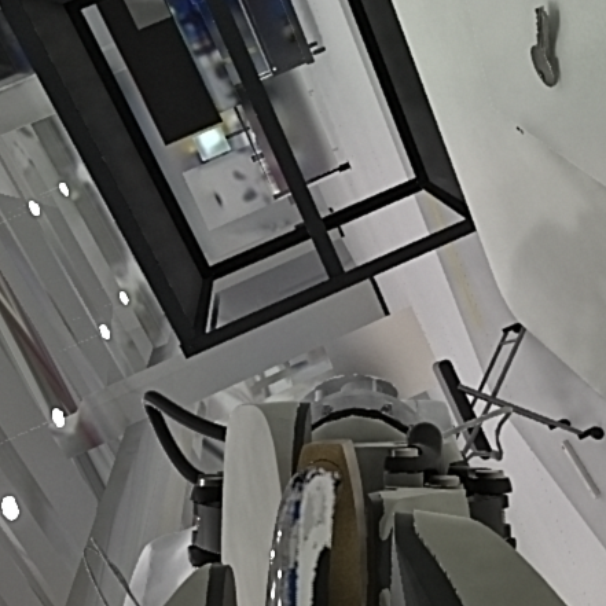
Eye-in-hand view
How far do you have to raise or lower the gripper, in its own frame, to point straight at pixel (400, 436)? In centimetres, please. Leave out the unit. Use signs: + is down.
7.5
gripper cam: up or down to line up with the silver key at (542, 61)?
up
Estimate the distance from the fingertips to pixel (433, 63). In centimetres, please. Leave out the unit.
40.8
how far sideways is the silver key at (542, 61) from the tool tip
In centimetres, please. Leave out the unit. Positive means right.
8.0
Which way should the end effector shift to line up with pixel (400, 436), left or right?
right
